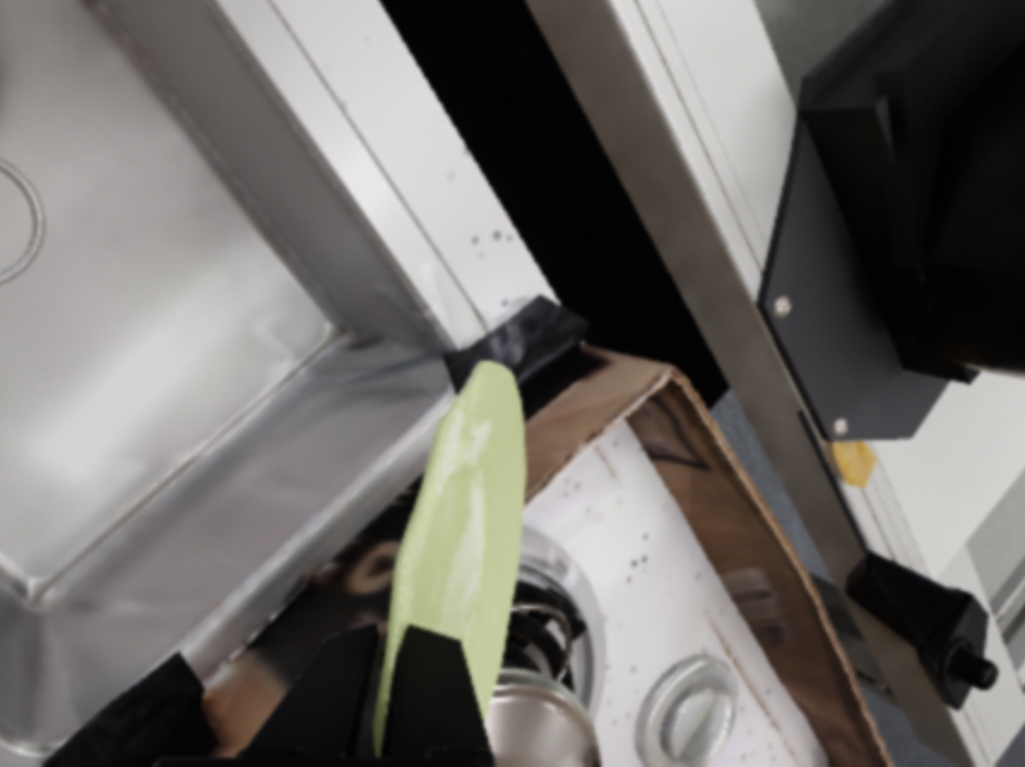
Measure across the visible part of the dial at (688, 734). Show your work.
Actual size: about 3.4 cm
Opposite edges: (666, 757), (728, 694)
Size in pixels = sqrt((728 - 666)^2 + (757 - 694)^2) = 88 px
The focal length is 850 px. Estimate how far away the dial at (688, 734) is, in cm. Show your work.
Depth = focal length * actual size / size in pixels = 850 * 3.4 / 88 = 32.8 cm
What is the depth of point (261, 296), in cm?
28.3
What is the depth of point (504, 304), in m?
0.254
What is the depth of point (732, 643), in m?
0.343
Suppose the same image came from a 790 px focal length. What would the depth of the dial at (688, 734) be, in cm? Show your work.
Depth = focal length * actual size / size in pixels = 790 * 3.4 / 88 = 30.5 cm
